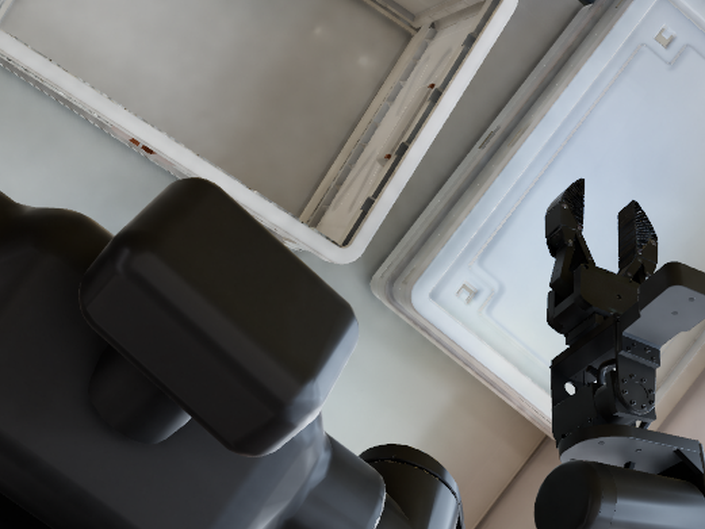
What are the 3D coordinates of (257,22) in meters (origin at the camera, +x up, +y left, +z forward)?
(0.310, 0.121, 1.386)

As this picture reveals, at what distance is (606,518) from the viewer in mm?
895

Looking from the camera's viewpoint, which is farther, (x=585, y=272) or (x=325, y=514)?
(x=585, y=272)

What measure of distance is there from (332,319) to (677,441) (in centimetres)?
45.4

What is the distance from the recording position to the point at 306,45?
1.41 metres

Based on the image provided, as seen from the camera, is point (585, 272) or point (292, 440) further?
point (585, 272)

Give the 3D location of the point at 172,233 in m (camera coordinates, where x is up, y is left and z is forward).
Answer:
(0.017, 0.097, 0.580)

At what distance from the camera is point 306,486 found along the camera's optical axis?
2.354 ft

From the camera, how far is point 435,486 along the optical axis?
2.625 ft

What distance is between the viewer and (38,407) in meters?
0.64

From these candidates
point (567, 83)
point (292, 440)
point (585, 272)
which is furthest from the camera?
point (567, 83)

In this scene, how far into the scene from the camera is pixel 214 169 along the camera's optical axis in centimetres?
109.1

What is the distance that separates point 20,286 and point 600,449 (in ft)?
1.76

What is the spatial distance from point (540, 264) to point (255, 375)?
0.80m

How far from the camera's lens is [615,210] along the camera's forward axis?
134.6cm

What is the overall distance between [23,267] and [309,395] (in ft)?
0.66

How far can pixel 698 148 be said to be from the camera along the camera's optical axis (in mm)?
1368
